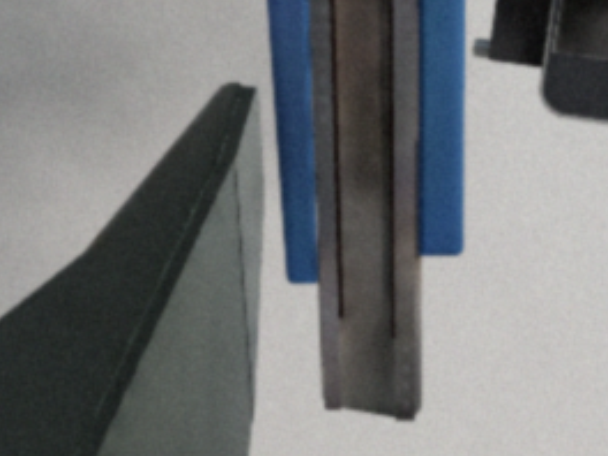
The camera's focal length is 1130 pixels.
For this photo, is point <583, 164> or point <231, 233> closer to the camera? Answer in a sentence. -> Checking point <583, 164> against point <231, 233>, the one with less depth is point <231, 233>.
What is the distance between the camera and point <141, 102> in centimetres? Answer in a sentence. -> The distance from the camera to point <141, 102> comes out to 34.1 cm.
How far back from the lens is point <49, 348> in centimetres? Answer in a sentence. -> The distance from the camera to point <49, 348> is 6.5 cm.
